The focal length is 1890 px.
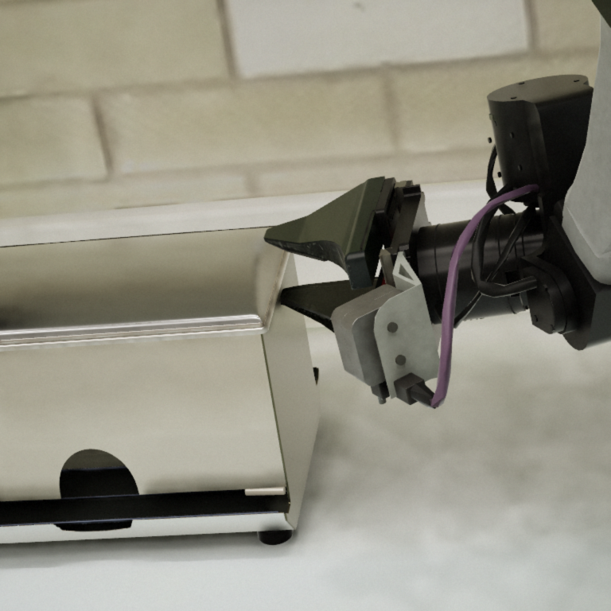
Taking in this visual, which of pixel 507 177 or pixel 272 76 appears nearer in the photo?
pixel 507 177

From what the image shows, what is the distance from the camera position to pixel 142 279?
113.7 centimetres

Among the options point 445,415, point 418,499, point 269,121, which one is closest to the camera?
point 418,499

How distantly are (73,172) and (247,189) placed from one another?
0.424 feet

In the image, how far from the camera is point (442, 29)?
1310 millimetres

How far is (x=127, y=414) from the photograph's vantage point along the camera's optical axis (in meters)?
1.136

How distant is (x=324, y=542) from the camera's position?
116.1 cm

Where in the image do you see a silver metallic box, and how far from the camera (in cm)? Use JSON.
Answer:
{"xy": [200, 262], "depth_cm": 114.2}

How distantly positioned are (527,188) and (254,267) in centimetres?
18.7

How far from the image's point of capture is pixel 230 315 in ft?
3.615

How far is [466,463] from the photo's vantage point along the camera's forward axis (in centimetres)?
121.6

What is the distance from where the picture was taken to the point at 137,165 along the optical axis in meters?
1.387

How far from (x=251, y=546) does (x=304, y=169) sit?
0.323m

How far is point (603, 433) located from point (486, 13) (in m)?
0.302

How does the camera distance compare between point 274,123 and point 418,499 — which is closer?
point 418,499

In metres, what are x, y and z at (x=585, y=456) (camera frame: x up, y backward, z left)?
(-0.096, -1.204, -0.179)

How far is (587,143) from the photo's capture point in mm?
938

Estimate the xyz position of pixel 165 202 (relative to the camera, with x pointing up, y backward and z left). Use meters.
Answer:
(0.076, -1.399, 0.104)
